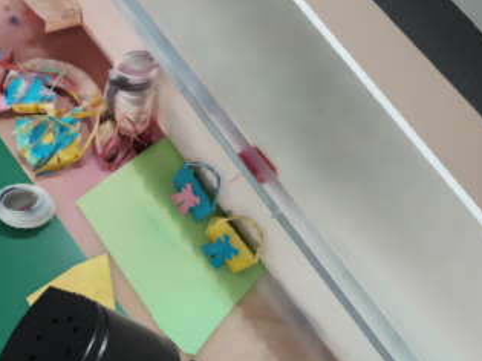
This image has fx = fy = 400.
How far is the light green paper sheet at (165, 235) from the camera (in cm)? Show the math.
Physical size ~ 37.4 cm
Edge pixels: (116, 170), (226, 314)
Apparent size = sqrt((226 - 116)**2 + (314 - 170)**2) = 181 px
Depth = focal length * physical size / apparent size = 400 * 37.4 / 181 = 82.7 cm
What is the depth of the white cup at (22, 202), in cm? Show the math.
Physical size ~ 8.1 cm
Edge pixels: (22, 183), (22, 227)
Apparent size = 227 - 183 = 44 px
Depth = focal length * physical size / apparent size = 400 * 8.1 / 44 = 73.6 cm
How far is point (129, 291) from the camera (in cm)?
76.5
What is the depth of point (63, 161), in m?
0.777
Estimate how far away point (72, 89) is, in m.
0.839
